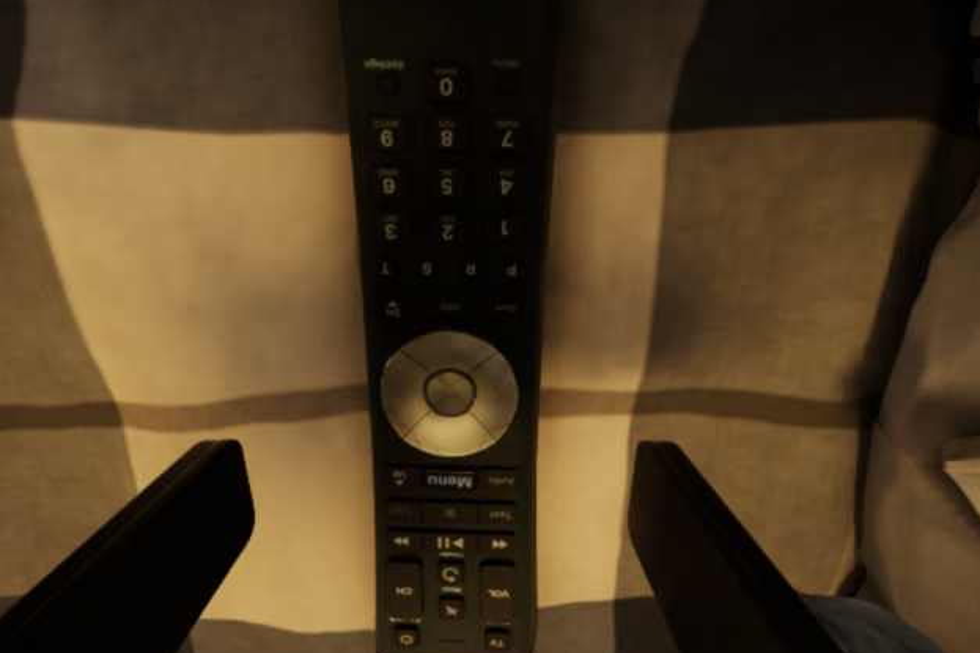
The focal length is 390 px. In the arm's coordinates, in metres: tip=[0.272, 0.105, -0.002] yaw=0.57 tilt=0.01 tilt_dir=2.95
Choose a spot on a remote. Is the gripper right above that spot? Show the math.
Remote: at (444, 413)
Spot straight below the gripper: (449, 409)
Gap right in the picture: about -0.001 m
Gap up in the picture: about -0.002 m
Picture right, in the arm's axes = (cos(yaw), sin(yaw)) = (cos(0.57), sin(0.57)) = (0.842, 0.540)
Picture up, in the arm's axes = (-sin(yaw), cos(yaw)) = (-0.540, 0.842)
Move = gap right * picture right + gap up * picture up = -0.001 * (0.842, 0.540) + (-0.002) * (-0.540, 0.842) = (0.000, -0.002) m
Goal = tip + move = (0.272, 0.105) + (0.000, -0.002) = (0.272, 0.103) m
Distance to move = sqrt(0.000^2 + (-0.002)^2) = 0.002 m
Lined up (within 0.02 m)? 0.002 < 0.02, so yes
